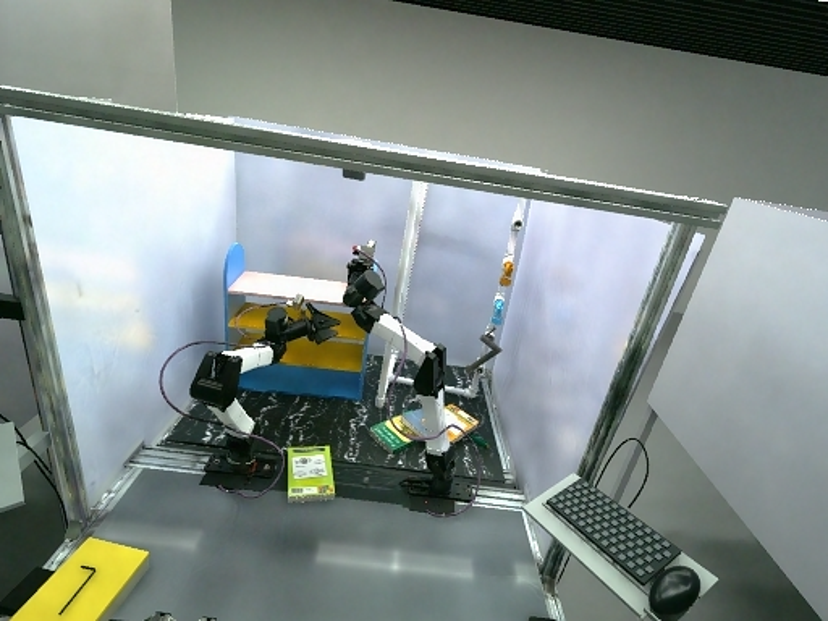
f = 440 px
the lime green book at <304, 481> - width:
13.1 centimeters.
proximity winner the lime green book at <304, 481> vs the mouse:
The mouse.
